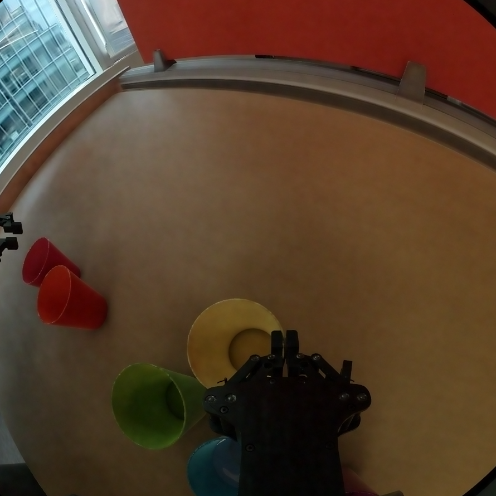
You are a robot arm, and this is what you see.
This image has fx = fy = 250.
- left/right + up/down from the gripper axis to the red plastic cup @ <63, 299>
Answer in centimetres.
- left 29.0 cm, down 3.3 cm
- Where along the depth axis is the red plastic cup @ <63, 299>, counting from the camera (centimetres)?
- 25.8 cm
